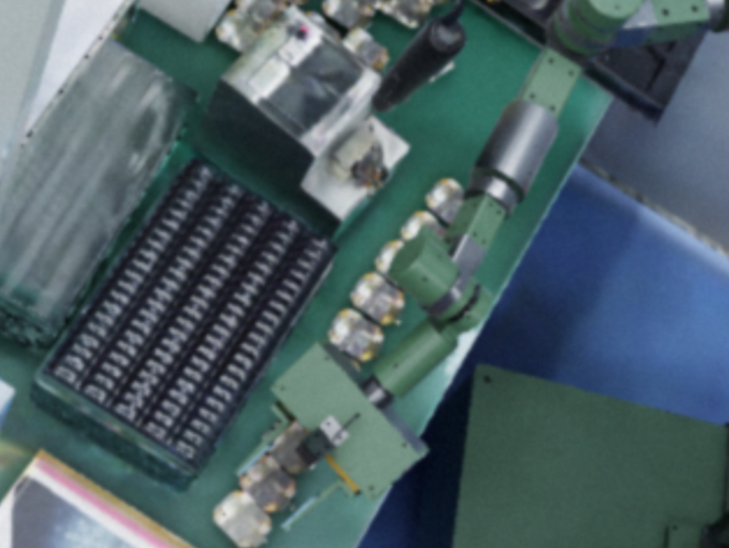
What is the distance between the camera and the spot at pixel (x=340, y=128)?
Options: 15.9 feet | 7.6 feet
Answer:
7.6 feet
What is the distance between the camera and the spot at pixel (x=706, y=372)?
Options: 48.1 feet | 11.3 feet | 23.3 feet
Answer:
11.3 feet
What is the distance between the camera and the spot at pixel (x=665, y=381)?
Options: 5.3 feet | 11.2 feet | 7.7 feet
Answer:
11.2 feet
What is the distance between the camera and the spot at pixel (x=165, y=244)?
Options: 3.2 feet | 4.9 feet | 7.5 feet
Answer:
7.5 feet
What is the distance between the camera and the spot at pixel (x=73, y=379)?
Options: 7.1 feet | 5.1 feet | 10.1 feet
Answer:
7.1 feet
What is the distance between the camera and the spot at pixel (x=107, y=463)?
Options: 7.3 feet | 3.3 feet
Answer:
7.3 feet
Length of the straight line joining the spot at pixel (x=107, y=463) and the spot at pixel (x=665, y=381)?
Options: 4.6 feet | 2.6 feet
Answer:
4.6 feet
